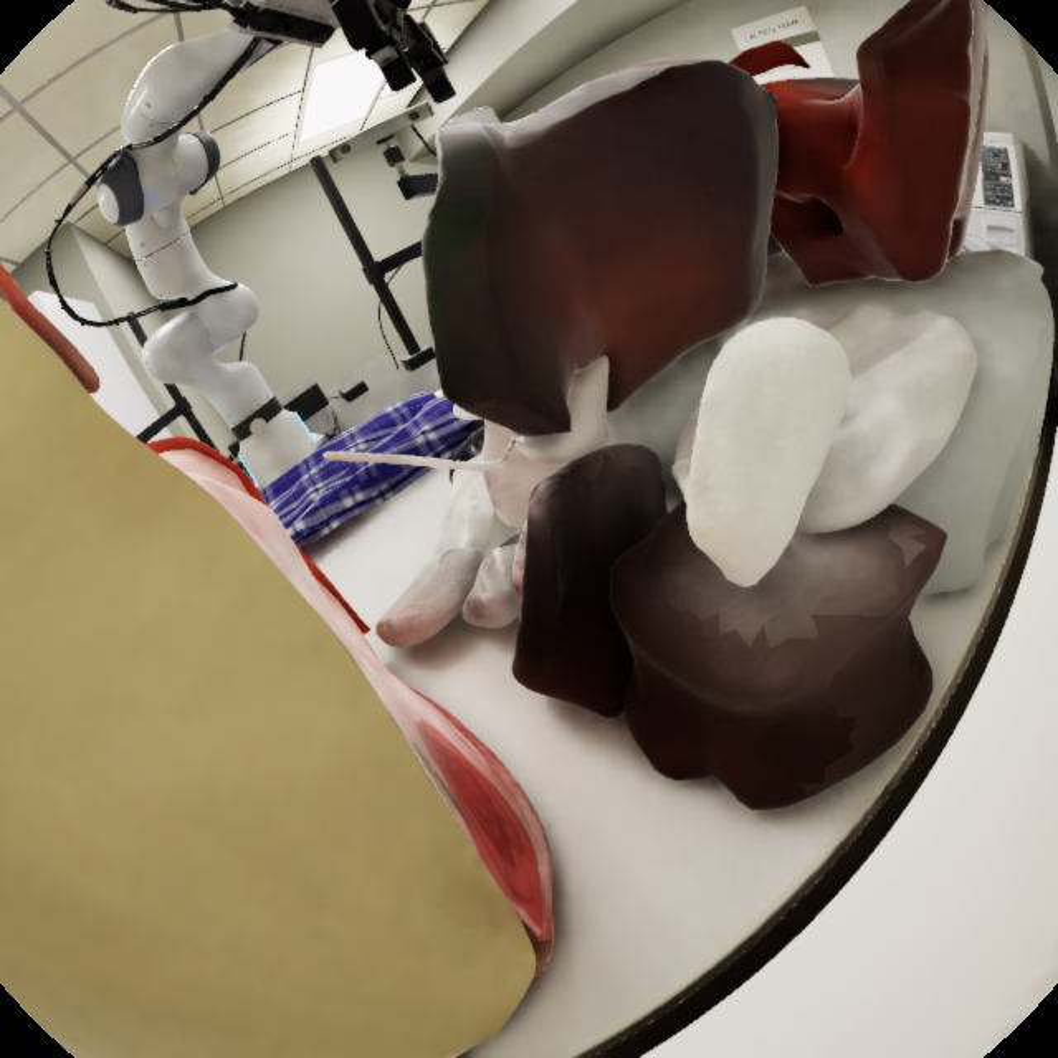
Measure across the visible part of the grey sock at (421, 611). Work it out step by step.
Actual size ≈ 7.8 cm
Edge pixels: (393, 646), (473, 548)
Size in the image = √((473 − 393)² + (646 − 548)²) = 127 px
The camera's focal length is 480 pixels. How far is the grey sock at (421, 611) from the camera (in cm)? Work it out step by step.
Distance = focal length × actual size / size in the image = 480 × 7.8 / 127 = 29.5 cm
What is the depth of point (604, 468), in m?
0.176
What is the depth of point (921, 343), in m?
0.131
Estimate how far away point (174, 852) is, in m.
0.078
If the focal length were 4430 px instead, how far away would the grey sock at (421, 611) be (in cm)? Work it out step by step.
Distance = focal length × actual size / size in the image = 4430 × 7.8 / 127 = 272.1 cm
